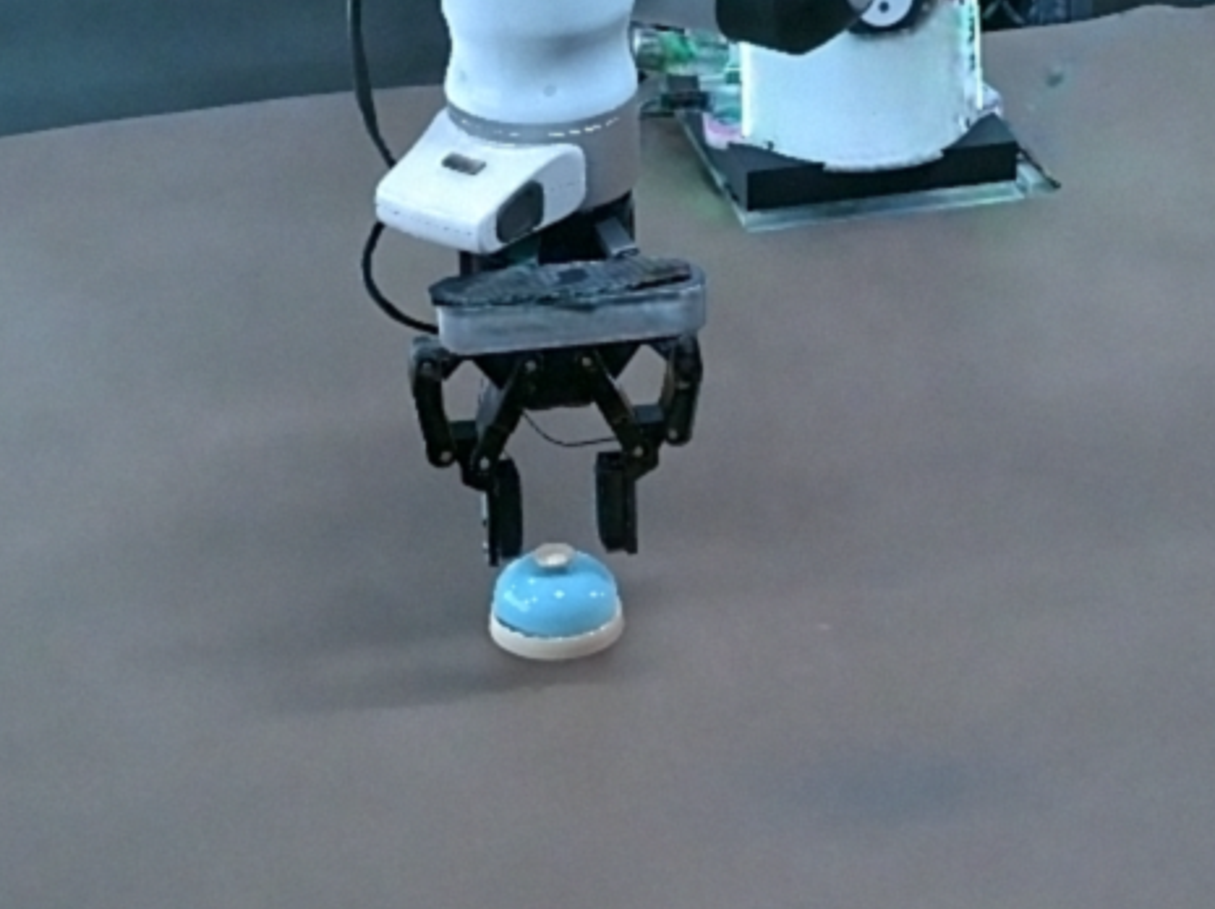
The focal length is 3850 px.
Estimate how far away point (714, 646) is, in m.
1.875
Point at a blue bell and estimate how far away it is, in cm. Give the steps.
Position in the image: (565, 594)
Edge pixels: (493, 602), (618, 602)
Size in the image = 618 − 493 = 125 px
Actual size ≈ 6.1 cm
Distance = focal length × actual size ÷ size in the image = 3850 × 6.1 ÷ 125 = 187.9 cm
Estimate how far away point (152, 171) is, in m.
2.387
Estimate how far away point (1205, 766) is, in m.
1.775
